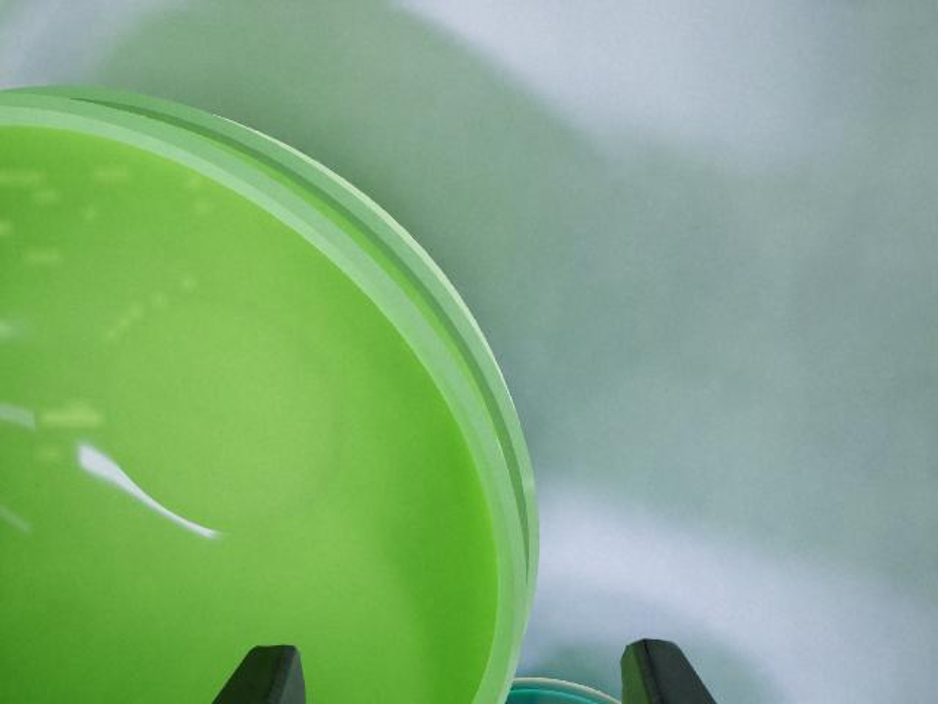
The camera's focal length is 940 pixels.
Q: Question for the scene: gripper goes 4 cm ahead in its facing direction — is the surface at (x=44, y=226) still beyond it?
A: Yes.
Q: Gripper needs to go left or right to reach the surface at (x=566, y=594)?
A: Right.
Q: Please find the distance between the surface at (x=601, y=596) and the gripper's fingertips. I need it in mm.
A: 94 mm.
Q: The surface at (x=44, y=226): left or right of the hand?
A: Left.
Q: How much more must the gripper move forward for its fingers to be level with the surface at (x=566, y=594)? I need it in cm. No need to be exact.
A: 7 cm.
